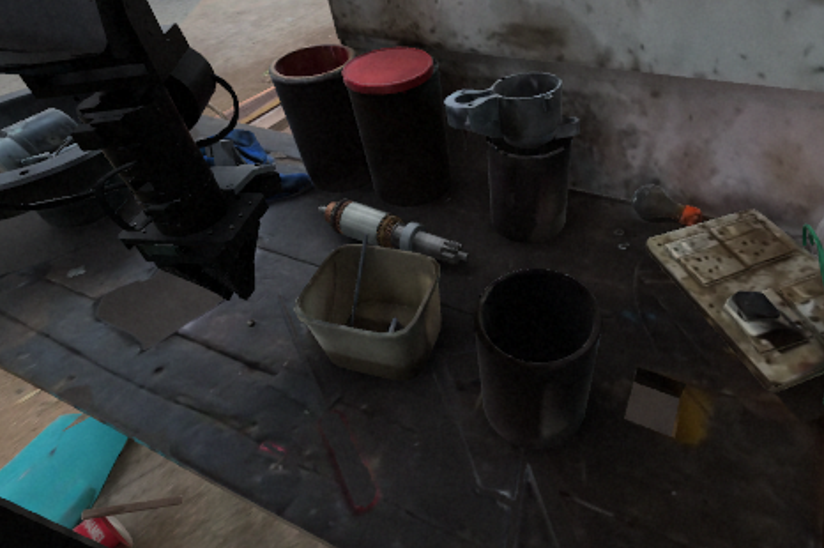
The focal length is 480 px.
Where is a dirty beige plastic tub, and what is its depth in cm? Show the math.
Pixel: (412, 289)
Opposite edges: (299, 295), (440, 323)
Size in the image = √((440 - 299)² + (323 - 295)²) = 144 px
Real size ≈ 13.5 cm
Depth = focal length · real size / size in the image = 480 · 13.5 / 144 = 45.0 cm
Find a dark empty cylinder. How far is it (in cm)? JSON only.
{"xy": [549, 365], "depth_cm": 32.0}
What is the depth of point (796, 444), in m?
0.40
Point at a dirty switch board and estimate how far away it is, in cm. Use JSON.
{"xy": [759, 248], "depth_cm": 48.2}
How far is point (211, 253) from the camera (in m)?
0.39
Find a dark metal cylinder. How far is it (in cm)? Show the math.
Pixel: (541, 191)
Opposite edges: (489, 190), (567, 190)
Size in the image = 567 - 489 = 78 px
Real size ≈ 8.9 cm
Depth = focal length · real size / size in the image = 480 · 8.9 / 78 = 54.8 cm
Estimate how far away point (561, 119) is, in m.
0.52
